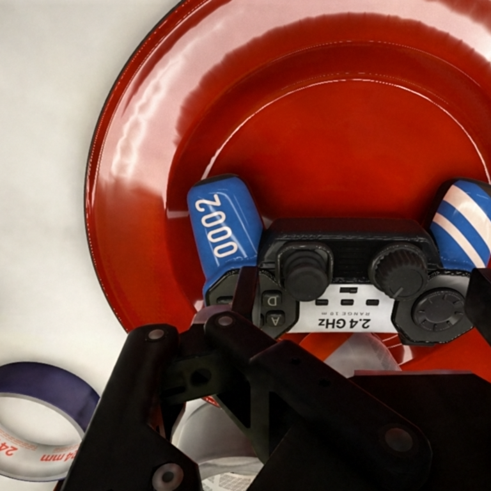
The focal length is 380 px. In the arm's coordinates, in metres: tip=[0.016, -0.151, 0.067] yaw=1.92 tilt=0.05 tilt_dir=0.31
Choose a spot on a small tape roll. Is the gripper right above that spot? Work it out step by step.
Small tape roll: pixel (42, 381)
Spot straight below the gripper: (353, 261)
Offset right in the picture: about -0.183 m
Offset up in the picture: about -0.099 m
Picture right, in the arm's axes = (cos(yaw), sin(yaw)) = (cos(1.92), sin(1.92)) = (-0.342, 0.940)
Picture up, in the arm's axes = (-sin(yaw), cos(yaw)) = (-0.940, -0.342)
Move = offset right * picture right + offset up * picture up = -0.183 * (-0.342, 0.940) + (-0.099) * (-0.940, -0.342) = (0.156, -0.138) m
Goal = tip + move = (0.016, -0.151) + (0.156, -0.138) = (0.172, -0.289) m
Length of the move = sqrt(0.156^2 + (-0.138)^2) = 0.208 m
Lined up (within 0.02 m)? 0.208 >= 0.02, so no
